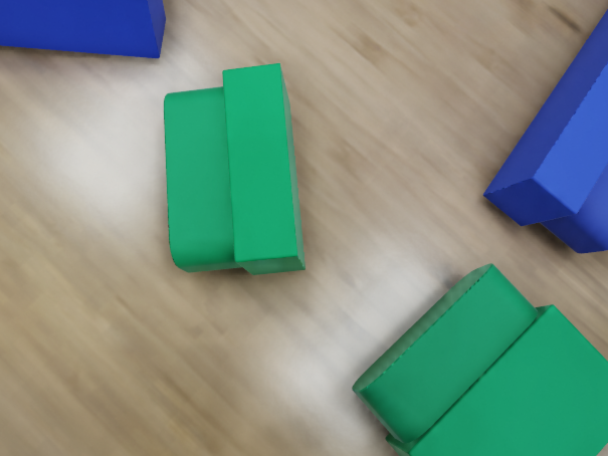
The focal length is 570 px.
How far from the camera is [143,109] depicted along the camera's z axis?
211mm

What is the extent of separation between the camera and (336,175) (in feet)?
0.694

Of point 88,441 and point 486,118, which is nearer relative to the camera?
point 88,441

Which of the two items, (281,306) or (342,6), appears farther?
(342,6)

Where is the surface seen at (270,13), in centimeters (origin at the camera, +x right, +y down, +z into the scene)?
(-1.3, -8.5, 22.4)

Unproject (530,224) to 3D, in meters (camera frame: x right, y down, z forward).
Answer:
(0.084, -0.001, 0.213)

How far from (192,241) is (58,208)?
6.0 centimetres

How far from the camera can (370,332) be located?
0.655 ft

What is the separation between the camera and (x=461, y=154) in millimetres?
217

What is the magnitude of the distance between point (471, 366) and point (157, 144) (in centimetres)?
13.2

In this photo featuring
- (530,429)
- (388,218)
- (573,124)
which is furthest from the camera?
(388,218)

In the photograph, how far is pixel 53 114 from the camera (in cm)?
20.8

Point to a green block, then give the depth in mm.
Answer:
(207, 195), 177 mm

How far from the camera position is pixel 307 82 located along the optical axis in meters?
0.219

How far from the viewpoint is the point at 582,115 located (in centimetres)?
18.7

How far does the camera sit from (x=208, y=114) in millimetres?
182

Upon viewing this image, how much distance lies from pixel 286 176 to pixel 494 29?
0.119 meters

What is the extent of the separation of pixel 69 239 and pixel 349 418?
11.4cm
